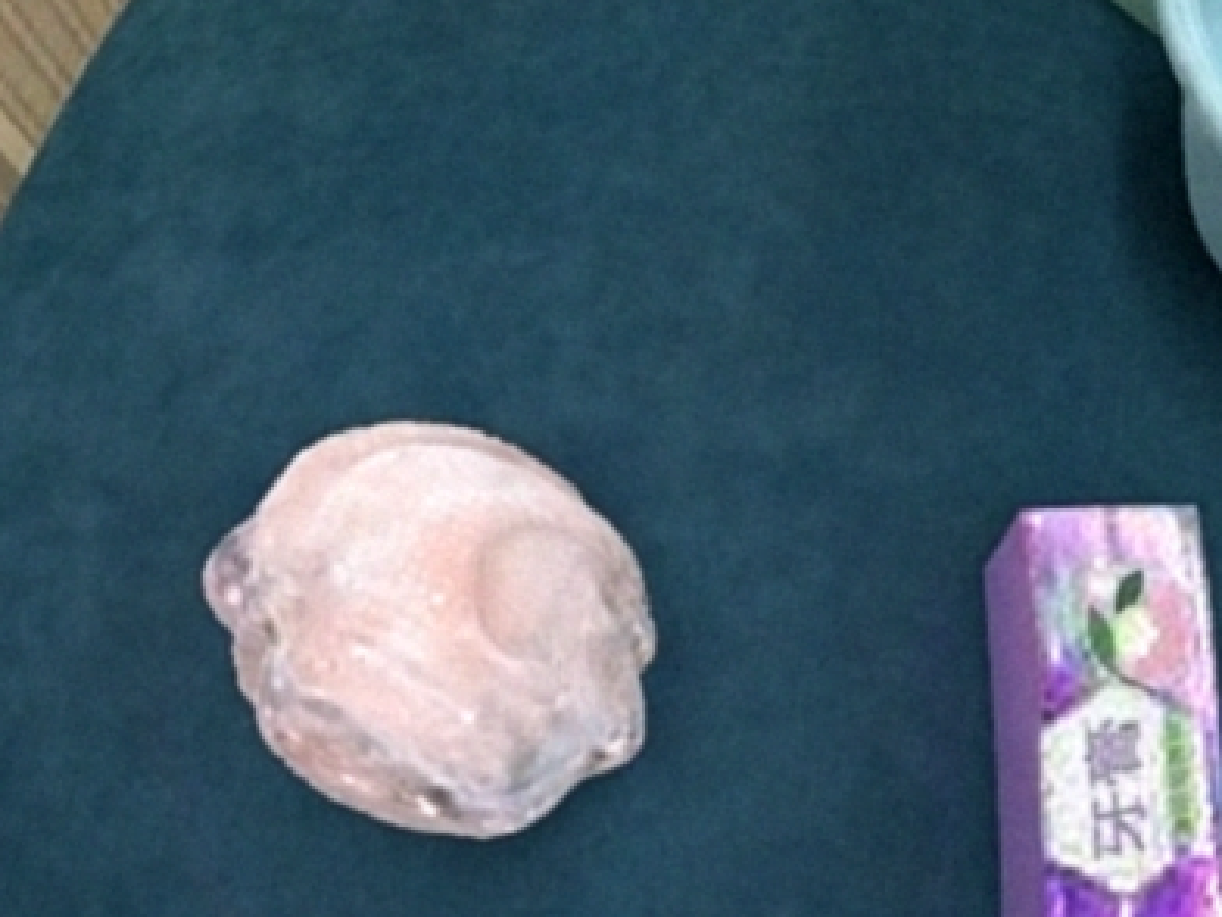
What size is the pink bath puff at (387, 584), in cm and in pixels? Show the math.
Physical size ≈ 11.3 cm
Edge pixels: (280, 477), (582, 779)
Size in the image = √((582 - 280)² + (779 - 477)²) = 427 px
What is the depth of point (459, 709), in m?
0.232
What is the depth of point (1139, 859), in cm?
23.6
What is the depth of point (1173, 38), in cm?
28.4
